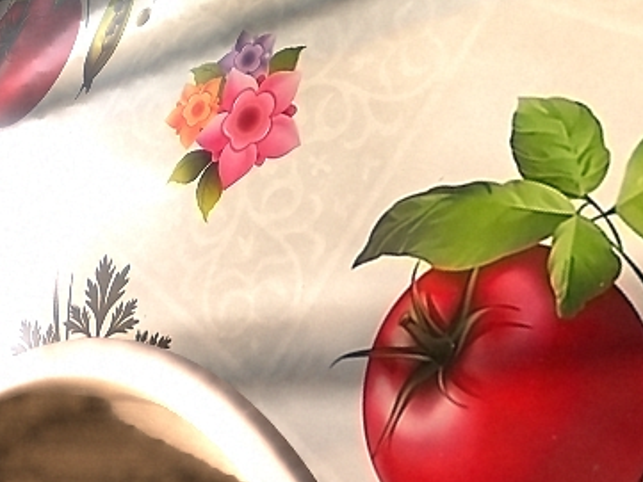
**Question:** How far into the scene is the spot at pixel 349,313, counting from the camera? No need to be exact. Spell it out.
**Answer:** nineteen centimetres

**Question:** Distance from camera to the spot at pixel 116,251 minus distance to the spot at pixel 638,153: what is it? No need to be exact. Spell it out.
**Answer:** nine centimetres

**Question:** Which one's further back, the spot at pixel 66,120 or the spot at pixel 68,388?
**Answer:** the spot at pixel 66,120

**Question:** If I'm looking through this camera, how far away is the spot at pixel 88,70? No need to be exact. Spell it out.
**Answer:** twenty-nine centimetres

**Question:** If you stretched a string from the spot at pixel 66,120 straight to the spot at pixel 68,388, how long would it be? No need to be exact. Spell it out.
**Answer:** nineteen centimetres

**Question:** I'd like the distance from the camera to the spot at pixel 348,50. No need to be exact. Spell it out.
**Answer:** twenty-two centimetres

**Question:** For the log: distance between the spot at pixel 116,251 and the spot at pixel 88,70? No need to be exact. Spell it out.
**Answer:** eight centimetres

